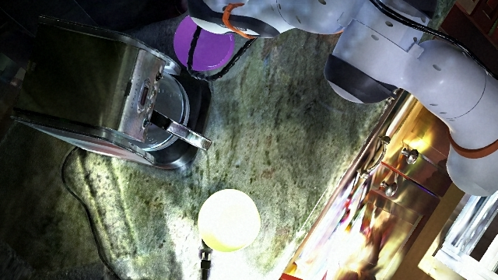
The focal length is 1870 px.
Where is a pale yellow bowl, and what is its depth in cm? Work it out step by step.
Position in the image: (238, 221)
Edge pixels: (214, 193), (242, 248)
Size in the image = √((242 - 214)² + (248 - 193)²) = 62 px
Physical size ≈ 11.5 cm
Depth = focal length · physical size / size in the image = 1870 · 11.5 / 62 = 346.9 cm
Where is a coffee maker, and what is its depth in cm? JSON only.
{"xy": [78, 108], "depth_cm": 327.4}
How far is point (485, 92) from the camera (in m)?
2.93
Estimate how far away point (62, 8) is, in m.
3.48
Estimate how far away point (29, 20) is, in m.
3.48
